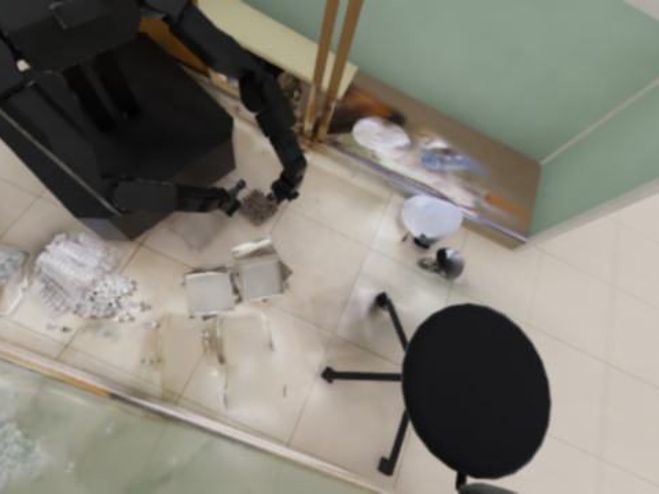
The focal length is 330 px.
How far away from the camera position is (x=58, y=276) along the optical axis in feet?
3.770

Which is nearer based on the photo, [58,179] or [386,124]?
[58,179]

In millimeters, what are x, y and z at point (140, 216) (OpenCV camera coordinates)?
(-639, -105, 1146)

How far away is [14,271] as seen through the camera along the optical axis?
3.719ft

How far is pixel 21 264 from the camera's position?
1.149m

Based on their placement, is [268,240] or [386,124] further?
[386,124]

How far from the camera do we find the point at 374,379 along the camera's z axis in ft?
3.835

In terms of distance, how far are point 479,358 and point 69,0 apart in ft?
3.844

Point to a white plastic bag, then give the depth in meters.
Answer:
[371,126], 1.413 meters

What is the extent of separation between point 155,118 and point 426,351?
3.792ft

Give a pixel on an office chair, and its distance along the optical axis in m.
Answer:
(504, 421), 0.806 m

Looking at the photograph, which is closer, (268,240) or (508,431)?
(508,431)

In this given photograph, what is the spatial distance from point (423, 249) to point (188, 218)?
1.002m

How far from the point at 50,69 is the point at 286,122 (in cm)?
58.4

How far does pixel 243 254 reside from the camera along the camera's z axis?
1254 mm

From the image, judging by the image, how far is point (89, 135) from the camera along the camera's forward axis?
1.104m

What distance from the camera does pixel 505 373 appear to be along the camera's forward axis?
0.847 meters

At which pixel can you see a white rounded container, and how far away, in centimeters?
(441, 217), 134.8 centimeters

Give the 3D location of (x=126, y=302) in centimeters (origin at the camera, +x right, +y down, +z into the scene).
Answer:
(-66.7, 18.4, 111.5)

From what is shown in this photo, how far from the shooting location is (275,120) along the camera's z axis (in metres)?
1.064
